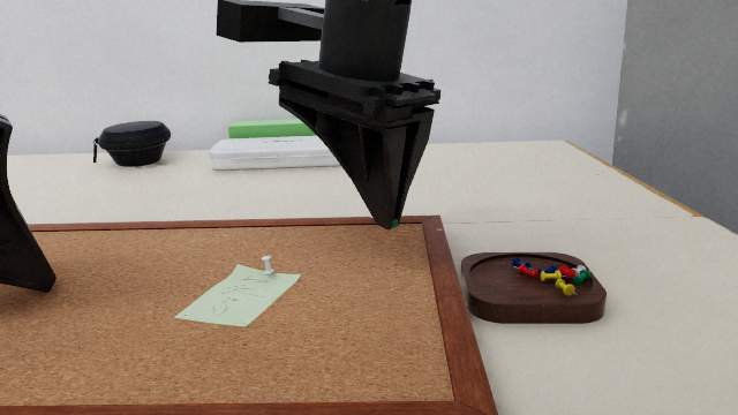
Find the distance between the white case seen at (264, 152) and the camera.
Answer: Looks like 0.790 m.
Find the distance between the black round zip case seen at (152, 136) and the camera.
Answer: Looks like 0.826 m.
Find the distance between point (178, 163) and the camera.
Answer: Looks like 0.858 m.
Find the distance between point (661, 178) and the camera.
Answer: Looks like 0.912 m.
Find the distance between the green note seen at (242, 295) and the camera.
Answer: Looks like 0.386 m.
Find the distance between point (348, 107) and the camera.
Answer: Looks like 0.376 m.
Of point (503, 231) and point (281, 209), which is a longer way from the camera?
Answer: The farther one is point (281, 209).
